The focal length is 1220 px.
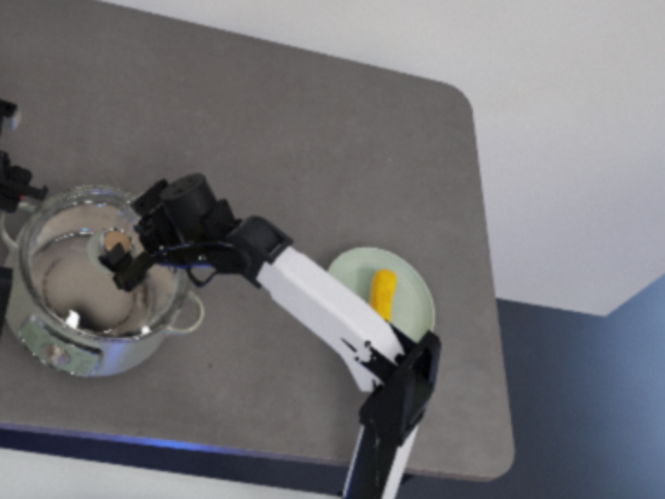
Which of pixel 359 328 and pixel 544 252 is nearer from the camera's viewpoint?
pixel 359 328

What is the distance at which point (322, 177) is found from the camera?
6.733 ft

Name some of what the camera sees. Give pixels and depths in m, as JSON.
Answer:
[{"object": "green steamer", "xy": [30, 330], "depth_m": 1.602}]

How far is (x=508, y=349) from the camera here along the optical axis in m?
3.023

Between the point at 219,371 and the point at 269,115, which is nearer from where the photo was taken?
the point at 219,371

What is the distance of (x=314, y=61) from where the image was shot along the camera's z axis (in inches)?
85.46

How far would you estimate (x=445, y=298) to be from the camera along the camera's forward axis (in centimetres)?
203.7

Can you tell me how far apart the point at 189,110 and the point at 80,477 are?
0.665 metres

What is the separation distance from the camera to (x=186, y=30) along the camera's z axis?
208.3 cm

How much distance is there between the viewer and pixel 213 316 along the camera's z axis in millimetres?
1837

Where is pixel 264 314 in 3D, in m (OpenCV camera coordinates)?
(-0.105, 0.100, 1.875)

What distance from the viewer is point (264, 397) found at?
5.927ft

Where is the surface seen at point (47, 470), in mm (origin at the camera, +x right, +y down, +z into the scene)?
(-380, 295, 1612)

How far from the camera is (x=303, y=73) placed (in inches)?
84.52

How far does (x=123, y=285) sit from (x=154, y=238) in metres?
0.070

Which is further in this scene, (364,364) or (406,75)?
(406,75)

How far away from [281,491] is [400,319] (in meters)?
0.376

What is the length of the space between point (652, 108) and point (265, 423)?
108.6 centimetres
